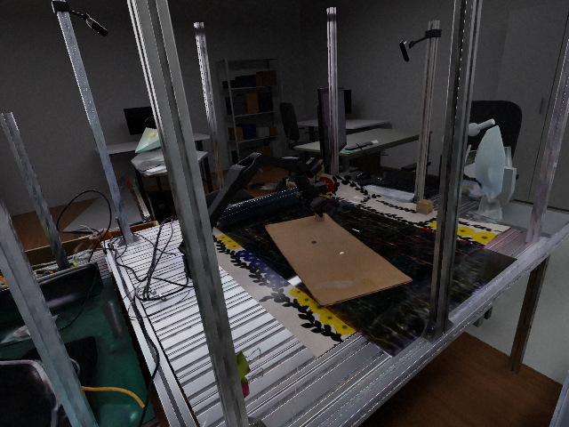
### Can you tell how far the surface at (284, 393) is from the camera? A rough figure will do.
61 cm

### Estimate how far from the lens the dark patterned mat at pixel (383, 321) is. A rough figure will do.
77 cm

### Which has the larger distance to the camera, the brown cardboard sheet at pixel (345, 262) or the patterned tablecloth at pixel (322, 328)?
the brown cardboard sheet

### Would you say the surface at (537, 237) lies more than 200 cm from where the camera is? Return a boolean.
false

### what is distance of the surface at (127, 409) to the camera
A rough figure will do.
65 cm

